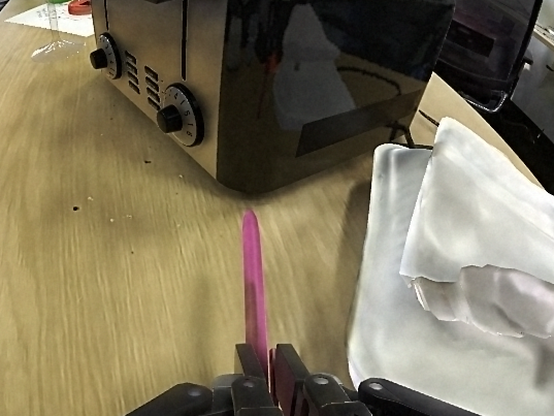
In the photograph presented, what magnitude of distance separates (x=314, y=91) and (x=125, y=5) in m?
0.176

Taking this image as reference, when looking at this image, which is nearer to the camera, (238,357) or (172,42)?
(238,357)

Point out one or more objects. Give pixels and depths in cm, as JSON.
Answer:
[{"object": "pink pen", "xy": [251, 264], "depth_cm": 19.4}]

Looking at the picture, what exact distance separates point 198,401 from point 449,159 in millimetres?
187

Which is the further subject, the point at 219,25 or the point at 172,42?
the point at 172,42

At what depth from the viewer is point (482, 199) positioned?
0.196 metres

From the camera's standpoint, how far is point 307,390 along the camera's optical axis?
0.115 meters

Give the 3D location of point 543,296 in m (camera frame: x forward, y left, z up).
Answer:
(0.137, -0.116, -0.030)

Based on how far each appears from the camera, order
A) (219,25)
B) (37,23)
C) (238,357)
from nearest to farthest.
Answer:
(238,357), (219,25), (37,23)

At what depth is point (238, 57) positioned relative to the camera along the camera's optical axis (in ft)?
0.699

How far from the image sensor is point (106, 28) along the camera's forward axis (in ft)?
1.068

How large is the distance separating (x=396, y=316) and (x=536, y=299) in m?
0.073

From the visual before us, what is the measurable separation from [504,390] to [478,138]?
0.562 feet

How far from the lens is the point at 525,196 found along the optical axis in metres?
0.224

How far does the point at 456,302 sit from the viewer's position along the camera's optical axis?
0.150m

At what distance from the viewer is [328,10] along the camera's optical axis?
0.204 m

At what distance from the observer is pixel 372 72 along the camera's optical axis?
0.274m

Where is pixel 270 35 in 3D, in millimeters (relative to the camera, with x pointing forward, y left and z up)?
(200, 0, 95)
